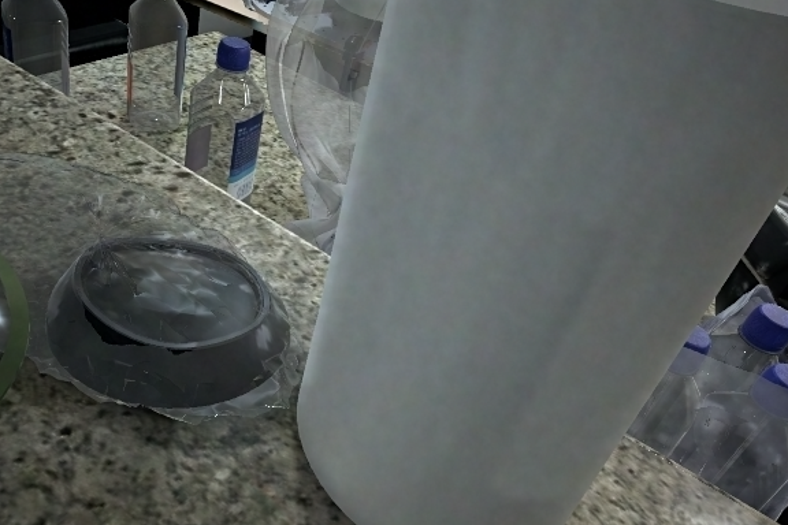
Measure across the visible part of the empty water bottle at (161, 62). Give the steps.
Physical size ≈ 6.3 cm
Edge pixels: (127, 61), (184, 64)
Size in pixels = √((184 - 127)² + (64 - 61)²) = 57 px
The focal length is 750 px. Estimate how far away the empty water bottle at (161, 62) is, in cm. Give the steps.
Depth = focal length · physical size / size in pixels = 750 · 6.3 / 57 = 82.9 cm
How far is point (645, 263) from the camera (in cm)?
25.3
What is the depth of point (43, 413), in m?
0.410
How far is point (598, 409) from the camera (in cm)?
30.2
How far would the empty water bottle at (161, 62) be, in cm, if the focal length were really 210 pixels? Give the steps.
Depth = focal length · physical size / size in pixels = 210 · 6.3 / 57 = 23.2 cm
